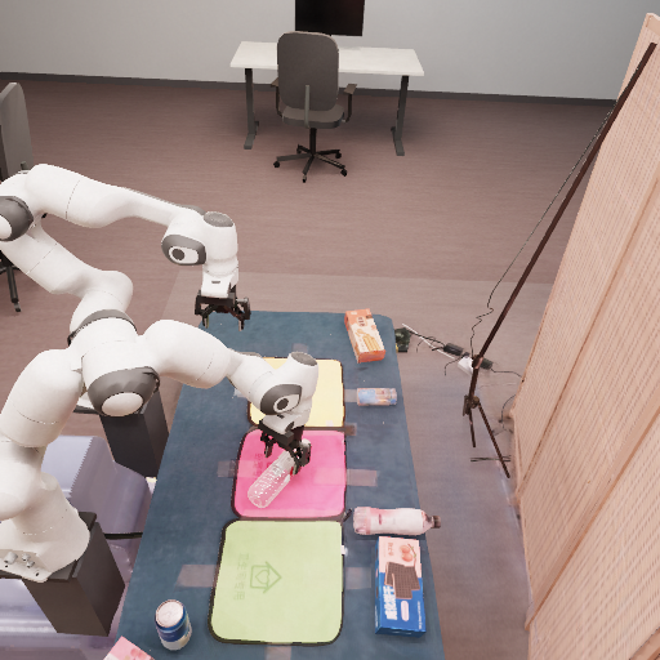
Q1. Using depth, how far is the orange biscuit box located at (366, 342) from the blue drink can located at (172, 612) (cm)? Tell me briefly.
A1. Best guess: 103 centimeters.

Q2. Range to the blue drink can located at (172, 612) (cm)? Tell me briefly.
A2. Somewhere near 112 centimeters.

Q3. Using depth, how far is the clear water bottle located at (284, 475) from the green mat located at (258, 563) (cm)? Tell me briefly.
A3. Close to 23 centimeters.

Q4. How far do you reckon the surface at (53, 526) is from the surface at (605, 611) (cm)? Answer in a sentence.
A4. They're about 124 centimeters apart.

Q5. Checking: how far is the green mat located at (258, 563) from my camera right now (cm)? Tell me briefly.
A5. Maybe 131 centimeters.

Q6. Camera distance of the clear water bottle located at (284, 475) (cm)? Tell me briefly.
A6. Around 145 centimeters.

